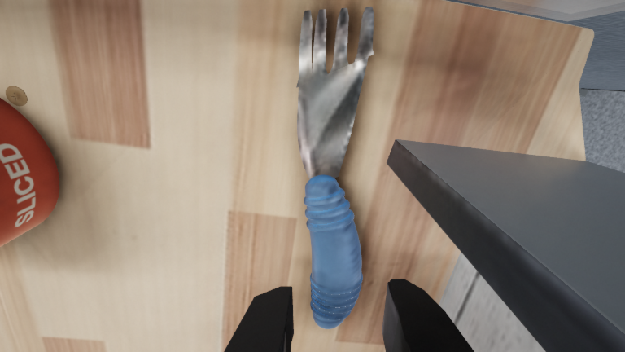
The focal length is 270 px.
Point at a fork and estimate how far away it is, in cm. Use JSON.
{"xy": [327, 229], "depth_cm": 10.0}
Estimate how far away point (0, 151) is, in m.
0.088
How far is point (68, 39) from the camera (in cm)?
9.2
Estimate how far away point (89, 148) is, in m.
0.105
